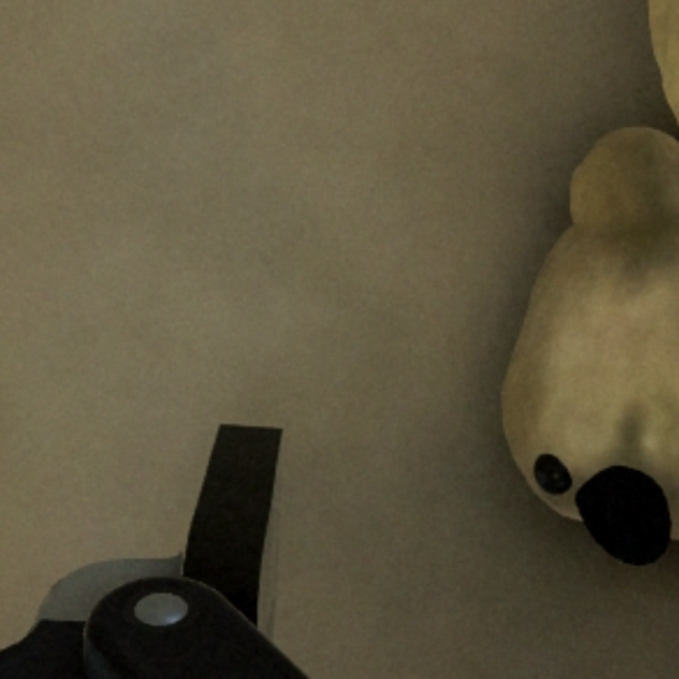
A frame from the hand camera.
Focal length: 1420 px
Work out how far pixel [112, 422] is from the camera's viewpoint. Its depth is about 23.7cm.
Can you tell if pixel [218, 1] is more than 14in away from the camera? No
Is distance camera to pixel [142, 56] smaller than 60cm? Yes
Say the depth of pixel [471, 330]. 23.1cm or so.
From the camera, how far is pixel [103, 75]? I'd say 24.2cm.
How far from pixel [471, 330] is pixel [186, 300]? The distance is about 4.7cm.
